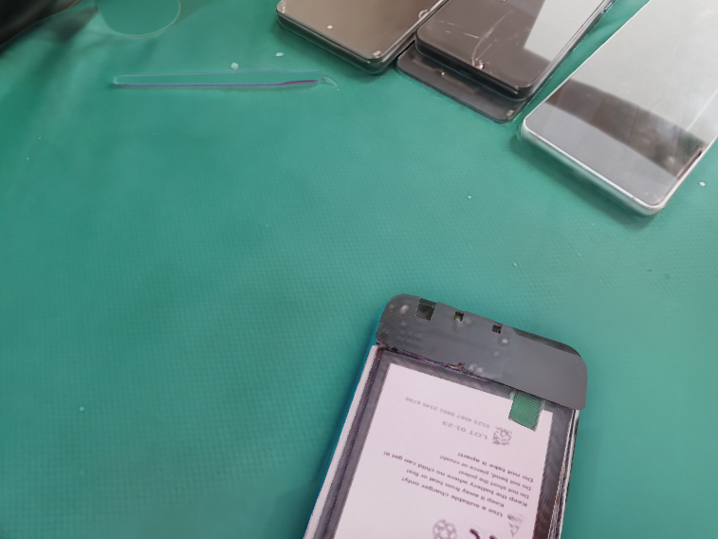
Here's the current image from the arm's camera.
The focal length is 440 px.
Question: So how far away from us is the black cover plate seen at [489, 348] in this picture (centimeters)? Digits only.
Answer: 14.9

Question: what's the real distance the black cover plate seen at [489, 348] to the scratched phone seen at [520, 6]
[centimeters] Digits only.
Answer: 20.7

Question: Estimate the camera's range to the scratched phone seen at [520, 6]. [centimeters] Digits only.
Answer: 24.2

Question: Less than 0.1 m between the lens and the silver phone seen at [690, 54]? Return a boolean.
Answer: False

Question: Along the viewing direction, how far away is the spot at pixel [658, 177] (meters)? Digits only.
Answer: 0.187

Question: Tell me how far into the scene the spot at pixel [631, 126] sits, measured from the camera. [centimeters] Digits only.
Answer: 20.0

